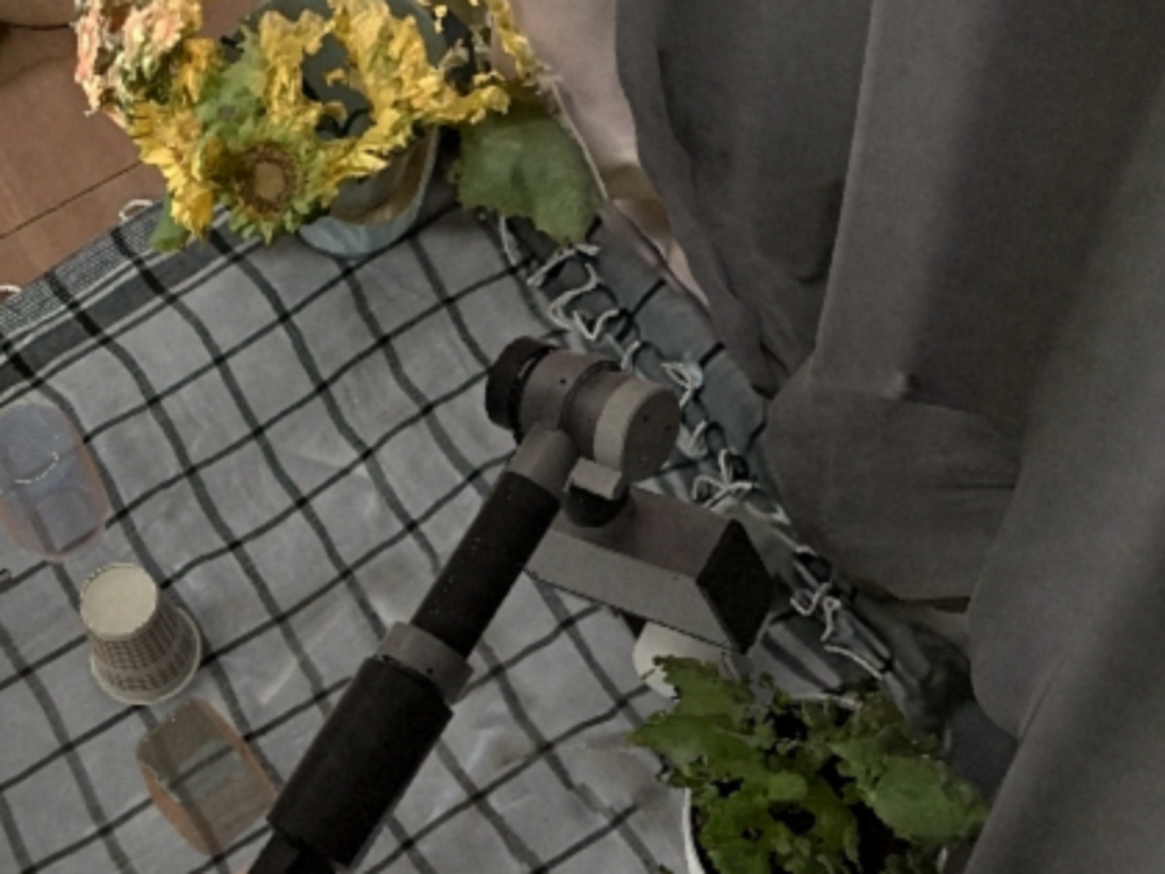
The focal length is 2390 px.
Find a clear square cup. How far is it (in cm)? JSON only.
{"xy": [203, 756], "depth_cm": 144.6}
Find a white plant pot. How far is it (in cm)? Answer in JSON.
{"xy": [778, 828], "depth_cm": 128.0}
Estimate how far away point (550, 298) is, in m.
1.657
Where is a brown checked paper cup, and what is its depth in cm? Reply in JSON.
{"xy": [151, 631], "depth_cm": 149.4}
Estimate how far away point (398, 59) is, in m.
1.457
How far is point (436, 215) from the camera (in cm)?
169.7
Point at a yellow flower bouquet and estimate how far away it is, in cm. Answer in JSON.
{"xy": [508, 148], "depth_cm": 150.7}
